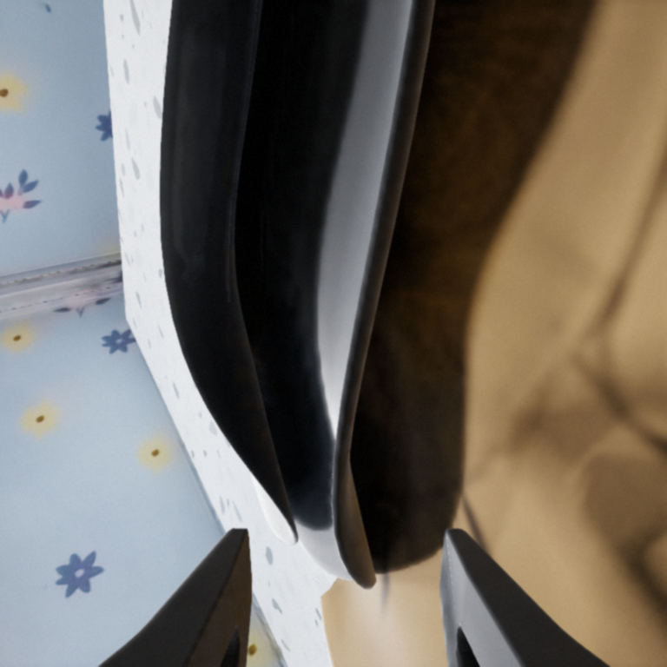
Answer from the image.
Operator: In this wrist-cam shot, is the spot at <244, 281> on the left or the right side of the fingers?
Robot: Left
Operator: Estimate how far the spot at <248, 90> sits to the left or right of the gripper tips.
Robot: 0.9 in to the left
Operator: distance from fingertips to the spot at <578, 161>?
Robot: 3.1 in
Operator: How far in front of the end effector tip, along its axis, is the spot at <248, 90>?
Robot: 3.3 in
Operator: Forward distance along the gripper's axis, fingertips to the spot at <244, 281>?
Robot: 5.2 in
